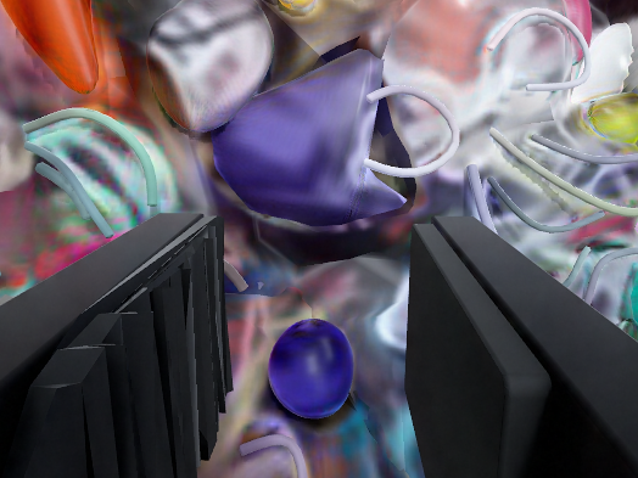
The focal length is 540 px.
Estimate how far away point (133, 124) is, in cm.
11.9
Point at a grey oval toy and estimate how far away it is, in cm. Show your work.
Position in the image: (206, 60)
Endpoints: (176, 4), (244, 105)
Size in the image = √((244 − 176)² + (105 − 4)²) = 122 px
Actual size ≈ 2.8 cm
Distance = focal length × actual size ÷ size in the image = 540 × 2.8 ÷ 122 = 12.4 cm
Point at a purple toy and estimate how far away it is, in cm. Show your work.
Position in the image: (324, 178)
Endpoints: (214, 158), (372, 133)
Size in the image = √((372 − 214)² + (158 − 133)²) = 160 px
Actual size ≈ 3.7 cm
Distance = focal length × actual size ÷ size in the image = 540 × 3.7 ÷ 160 = 12.5 cm
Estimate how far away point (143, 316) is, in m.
0.043
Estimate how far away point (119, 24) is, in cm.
12.3
